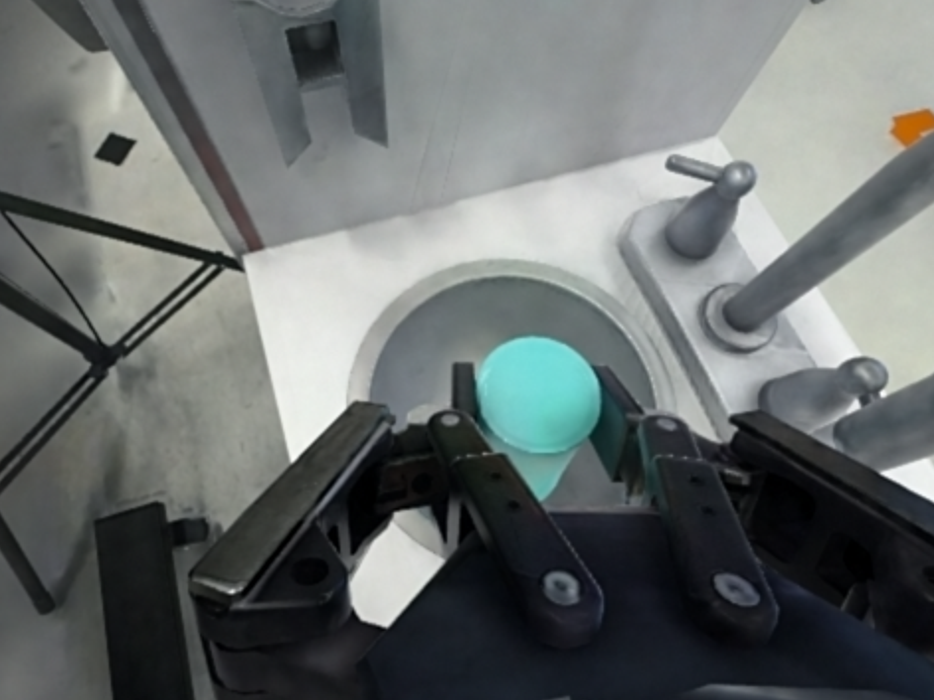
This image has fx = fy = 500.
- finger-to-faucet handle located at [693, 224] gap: 0.149 metres
